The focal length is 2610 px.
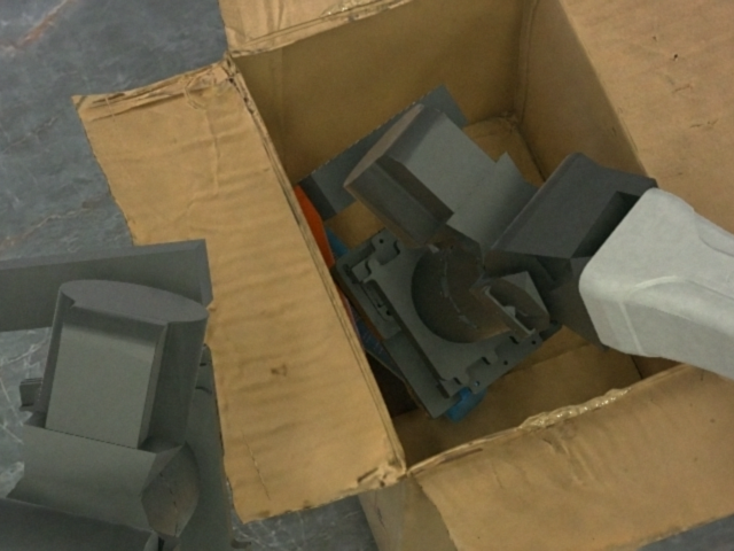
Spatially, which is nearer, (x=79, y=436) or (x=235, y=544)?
(x=79, y=436)

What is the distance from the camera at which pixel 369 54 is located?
1.46 metres

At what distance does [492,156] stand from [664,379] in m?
0.28

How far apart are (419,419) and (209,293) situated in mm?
457

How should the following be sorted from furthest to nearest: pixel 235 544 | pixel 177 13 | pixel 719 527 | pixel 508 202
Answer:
1. pixel 177 13
2. pixel 719 527
3. pixel 508 202
4. pixel 235 544

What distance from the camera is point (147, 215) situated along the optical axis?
1333 millimetres

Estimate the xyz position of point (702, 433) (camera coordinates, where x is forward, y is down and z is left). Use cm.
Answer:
(128.8, 7.8, -16.6)

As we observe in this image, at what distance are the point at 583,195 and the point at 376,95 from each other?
288mm

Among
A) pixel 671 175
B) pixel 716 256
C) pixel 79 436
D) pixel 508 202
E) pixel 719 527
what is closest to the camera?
pixel 79 436

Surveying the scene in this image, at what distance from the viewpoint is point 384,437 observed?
1298mm

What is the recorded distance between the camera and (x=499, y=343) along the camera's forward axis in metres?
1.40

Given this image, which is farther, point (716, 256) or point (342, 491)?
point (342, 491)

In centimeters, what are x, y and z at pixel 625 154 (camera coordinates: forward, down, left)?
(138.4, -6.4, -13.7)

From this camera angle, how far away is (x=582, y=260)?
3.963 feet

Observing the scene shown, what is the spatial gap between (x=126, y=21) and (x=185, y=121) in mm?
257

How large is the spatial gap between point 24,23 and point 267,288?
0.36 metres

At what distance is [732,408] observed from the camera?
129.5 centimetres

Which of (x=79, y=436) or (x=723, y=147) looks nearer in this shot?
(x=79, y=436)

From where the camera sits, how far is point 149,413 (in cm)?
95.4

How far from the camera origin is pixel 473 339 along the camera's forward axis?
1.38m

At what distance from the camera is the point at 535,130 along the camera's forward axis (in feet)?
5.10

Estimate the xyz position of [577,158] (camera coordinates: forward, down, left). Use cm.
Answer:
(125.0, -5.6, -10.1)

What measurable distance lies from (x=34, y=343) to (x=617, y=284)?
446mm
